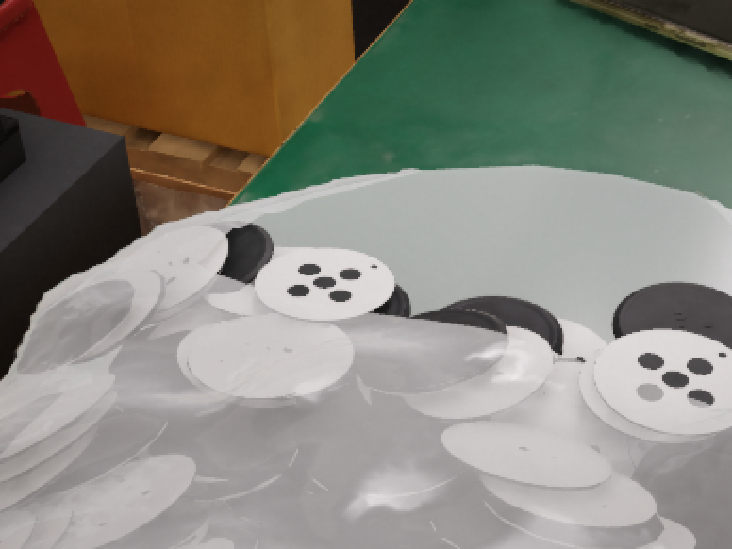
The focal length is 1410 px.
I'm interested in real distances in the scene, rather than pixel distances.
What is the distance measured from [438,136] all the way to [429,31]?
119 millimetres

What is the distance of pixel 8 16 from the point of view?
5.027 feet

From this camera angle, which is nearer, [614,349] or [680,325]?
[614,349]

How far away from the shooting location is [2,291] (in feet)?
2.383

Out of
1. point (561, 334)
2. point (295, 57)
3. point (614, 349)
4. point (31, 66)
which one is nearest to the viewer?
point (614, 349)

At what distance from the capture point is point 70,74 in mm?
1966

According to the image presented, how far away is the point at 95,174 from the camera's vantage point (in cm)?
77.9

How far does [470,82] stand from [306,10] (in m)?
1.058

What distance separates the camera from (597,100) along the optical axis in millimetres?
797

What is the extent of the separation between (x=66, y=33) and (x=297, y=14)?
13.20 inches

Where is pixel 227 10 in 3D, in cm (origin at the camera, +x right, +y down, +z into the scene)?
(-17.5, -33.3, 177.5)

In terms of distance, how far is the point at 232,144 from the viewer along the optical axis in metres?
1.910

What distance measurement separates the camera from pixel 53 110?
5.360ft

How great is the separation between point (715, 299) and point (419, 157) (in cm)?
18.7

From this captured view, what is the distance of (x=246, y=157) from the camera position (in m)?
1.937

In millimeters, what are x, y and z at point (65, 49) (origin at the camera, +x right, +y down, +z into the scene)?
(-416, -310, 1942)

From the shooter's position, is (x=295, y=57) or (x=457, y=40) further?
(x=295, y=57)
